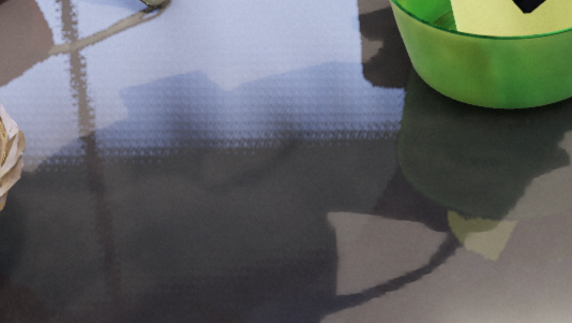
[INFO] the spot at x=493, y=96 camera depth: 1011 mm.
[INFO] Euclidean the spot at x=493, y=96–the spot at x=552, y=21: 42 mm.
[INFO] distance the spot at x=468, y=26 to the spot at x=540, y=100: 46 mm.
